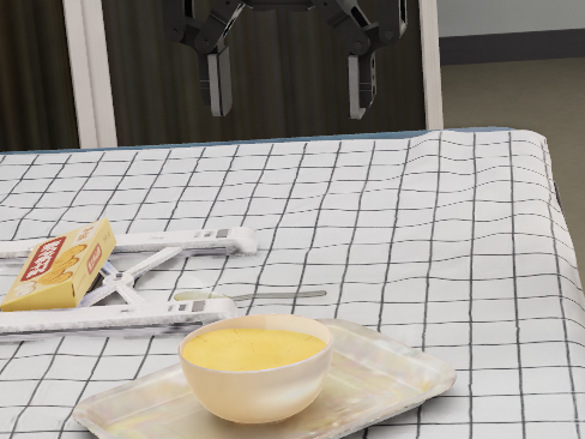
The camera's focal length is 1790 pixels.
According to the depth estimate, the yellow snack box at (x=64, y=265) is 5.2 ft from the camera.
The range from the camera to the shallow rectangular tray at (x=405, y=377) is 4.6 ft.
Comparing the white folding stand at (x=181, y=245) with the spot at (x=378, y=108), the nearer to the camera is the white folding stand at (x=181, y=245).
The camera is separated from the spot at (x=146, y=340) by 5.0 ft.
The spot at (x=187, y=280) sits 5.4 ft from the camera.
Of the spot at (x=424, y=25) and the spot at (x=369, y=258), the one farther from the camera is the spot at (x=424, y=25).
